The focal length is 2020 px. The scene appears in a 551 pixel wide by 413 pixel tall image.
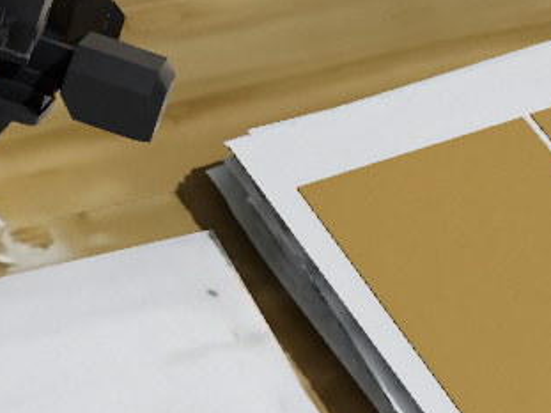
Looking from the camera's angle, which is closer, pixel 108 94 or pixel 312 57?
pixel 108 94

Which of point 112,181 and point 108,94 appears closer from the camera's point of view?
point 108,94

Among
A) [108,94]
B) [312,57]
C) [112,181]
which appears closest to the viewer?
[108,94]

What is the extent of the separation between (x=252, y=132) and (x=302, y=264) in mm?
94

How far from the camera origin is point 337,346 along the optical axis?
1.140 meters

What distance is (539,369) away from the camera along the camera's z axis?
1.109m

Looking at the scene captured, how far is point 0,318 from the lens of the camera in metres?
1.109

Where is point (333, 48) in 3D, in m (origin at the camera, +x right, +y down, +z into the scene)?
(0.038, -0.104, 1.323)

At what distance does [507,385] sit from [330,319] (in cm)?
10.9

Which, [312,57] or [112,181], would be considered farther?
[312,57]

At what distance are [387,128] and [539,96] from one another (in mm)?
114

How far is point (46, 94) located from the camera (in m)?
0.804

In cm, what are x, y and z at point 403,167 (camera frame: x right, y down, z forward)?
(7.5, -2.3, 118.5)

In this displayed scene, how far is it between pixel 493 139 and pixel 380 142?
74 mm

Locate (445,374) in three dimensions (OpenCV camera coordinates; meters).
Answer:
(0.092, 0.091, 1.089)

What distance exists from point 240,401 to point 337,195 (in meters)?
0.133

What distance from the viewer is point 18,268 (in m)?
1.138

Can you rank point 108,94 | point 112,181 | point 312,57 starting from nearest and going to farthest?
point 108,94, point 112,181, point 312,57

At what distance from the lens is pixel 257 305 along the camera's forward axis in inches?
45.80

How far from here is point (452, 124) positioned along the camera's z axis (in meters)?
1.222

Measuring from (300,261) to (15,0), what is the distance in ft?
1.421

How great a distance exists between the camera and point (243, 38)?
1308mm

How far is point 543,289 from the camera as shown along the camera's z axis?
3.769 ft
